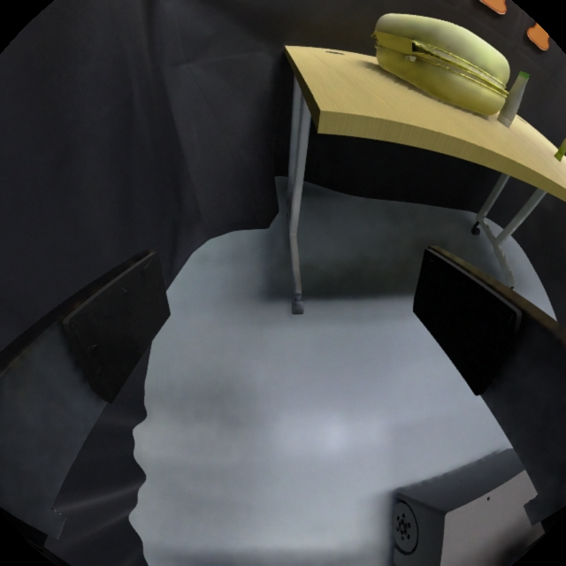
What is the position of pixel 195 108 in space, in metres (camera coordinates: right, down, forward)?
(-0.292, -0.579, 0.655)

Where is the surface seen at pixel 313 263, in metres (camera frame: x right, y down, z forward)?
(0.125, -0.078, 1.023)

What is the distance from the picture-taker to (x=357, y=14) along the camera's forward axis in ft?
1.51

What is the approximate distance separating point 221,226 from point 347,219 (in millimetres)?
596

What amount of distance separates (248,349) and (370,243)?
71.0 cm

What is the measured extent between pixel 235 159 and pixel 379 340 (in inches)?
33.49

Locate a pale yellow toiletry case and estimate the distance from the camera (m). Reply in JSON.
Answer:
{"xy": [413, 52], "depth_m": 0.261}

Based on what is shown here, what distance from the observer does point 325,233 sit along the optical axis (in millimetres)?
1114

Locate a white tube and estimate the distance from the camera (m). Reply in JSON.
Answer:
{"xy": [506, 110], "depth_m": 0.299}

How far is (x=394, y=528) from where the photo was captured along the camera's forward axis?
461mm

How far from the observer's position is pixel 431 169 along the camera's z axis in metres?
1.07

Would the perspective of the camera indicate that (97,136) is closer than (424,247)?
Yes

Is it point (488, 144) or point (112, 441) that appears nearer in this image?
point (488, 144)

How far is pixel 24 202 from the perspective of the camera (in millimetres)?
226

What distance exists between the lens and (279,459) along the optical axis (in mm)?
637

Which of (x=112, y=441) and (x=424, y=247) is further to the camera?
(x=424, y=247)

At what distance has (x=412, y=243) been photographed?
1112 millimetres

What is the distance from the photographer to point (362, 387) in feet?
2.50

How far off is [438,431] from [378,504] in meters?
0.33
